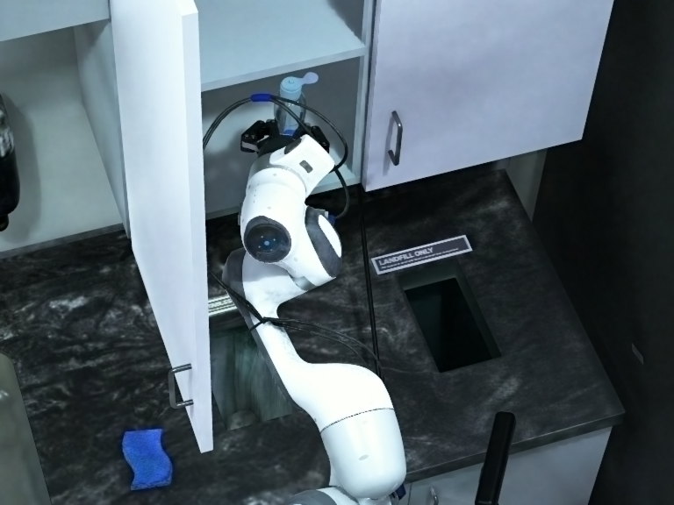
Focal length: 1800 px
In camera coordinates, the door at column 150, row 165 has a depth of 2.44 m.
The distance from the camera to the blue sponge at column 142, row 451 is 3.18 m.
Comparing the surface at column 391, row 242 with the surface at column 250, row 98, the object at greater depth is the surface at column 391, row 242.
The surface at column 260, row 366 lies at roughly 3.59 m from the camera.
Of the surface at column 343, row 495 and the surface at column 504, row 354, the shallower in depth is the surface at column 343, row 495.
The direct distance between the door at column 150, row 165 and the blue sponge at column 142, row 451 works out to 0.88 m.
